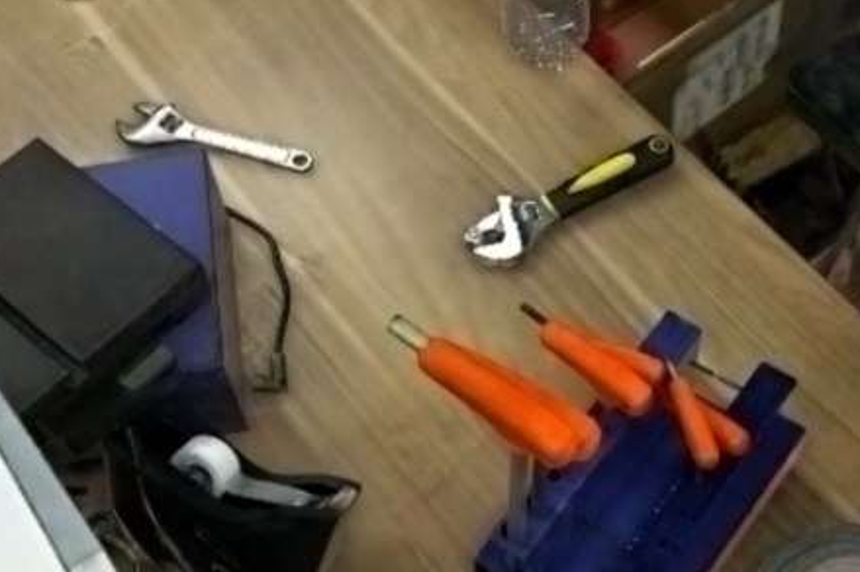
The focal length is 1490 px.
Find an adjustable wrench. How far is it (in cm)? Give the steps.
Location: (565, 198)
Edge pixels: (474, 253), (654, 135)
Apparent size = sqrt((654 - 474)^2 + (253 - 135)^2) = 215 px
Actual size: about 16.2 cm
Distance from the camera = focal length * actual size / apparent size = 1490 * 16.2 / 215 = 112.3 cm
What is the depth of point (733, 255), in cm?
105.4
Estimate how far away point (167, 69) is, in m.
1.137
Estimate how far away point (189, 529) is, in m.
0.886
